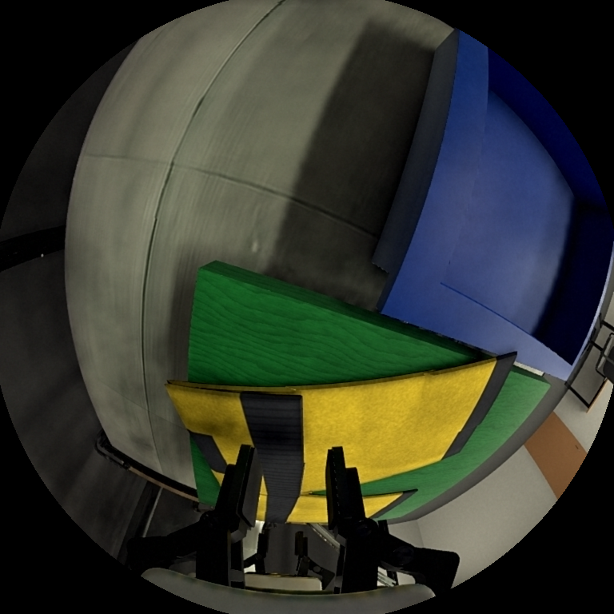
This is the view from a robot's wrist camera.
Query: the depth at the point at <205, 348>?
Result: about 4.0 inches
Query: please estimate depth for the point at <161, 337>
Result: about 7.2 inches
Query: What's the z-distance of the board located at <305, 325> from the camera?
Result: about 3.8 inches
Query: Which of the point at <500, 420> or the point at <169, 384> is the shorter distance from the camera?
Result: the point at <169, 384>
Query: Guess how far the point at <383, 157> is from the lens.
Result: about 5.0 inches
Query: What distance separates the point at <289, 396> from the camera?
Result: about 4.0 inches
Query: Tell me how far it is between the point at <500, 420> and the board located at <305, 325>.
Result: about 9.2 inches
